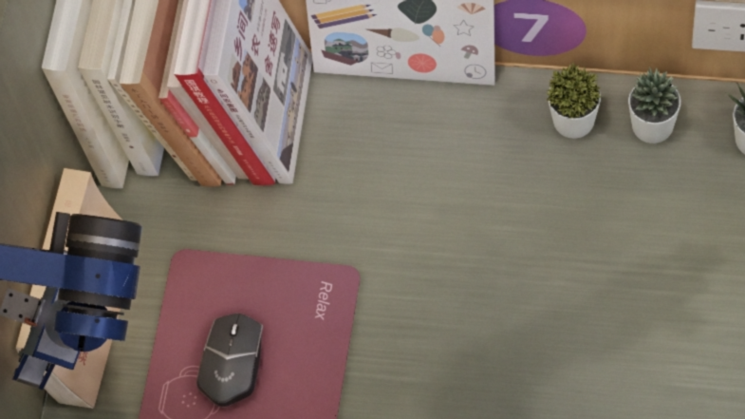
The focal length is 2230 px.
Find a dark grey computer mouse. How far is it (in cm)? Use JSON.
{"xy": [229, 350], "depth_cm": 237.0}
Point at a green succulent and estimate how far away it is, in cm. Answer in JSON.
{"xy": [646, 105], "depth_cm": 243.9}
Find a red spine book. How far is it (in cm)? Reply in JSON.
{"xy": [198, 39], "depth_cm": 229.9}
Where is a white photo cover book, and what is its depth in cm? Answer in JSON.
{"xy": [249, 68], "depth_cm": 237.0}
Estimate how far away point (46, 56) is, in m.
2.273
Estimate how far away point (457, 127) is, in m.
2.518
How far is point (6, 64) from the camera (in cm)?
215.7
